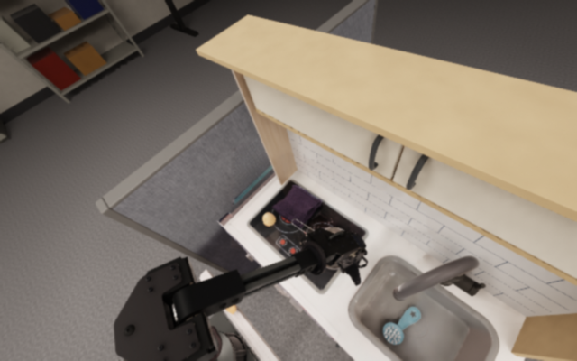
[INFO] true distance the teal brush at <393, 330> to the purple napkin at <302, 206>: 35 cm.
[INFO] depth reading for the teal brush at <393, 330>: 51 cm.
[INFO] camera depth of the purple napkin at <302, 206>: 64 cm.
[INFO] distance between the spot at pixel <63, 250> and the spot at pixel <574, 332>: 228 cm.
[INFO] the spot at pixel <253, 356>/the spot at pixel <290, 74> closer to camera: The spot at pixel <290, 74>.
[INFO] the spot at pixel <385, 291> distance from viewpoint: 57 cm.
[INFO] real distance the spot at pixel <253, 356> to the spot at pixel <290, 74>: 55 cm.
